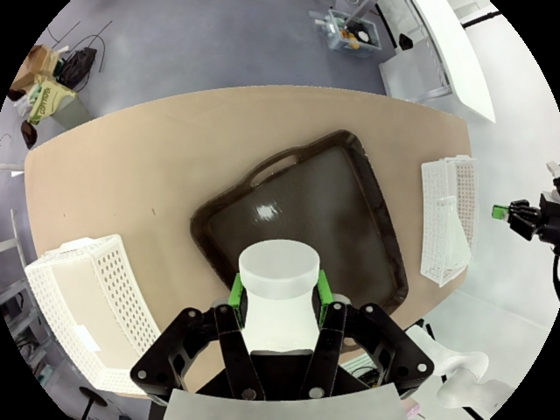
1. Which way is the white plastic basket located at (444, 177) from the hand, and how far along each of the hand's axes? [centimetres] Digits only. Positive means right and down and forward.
33.6, -7.0, 18.3
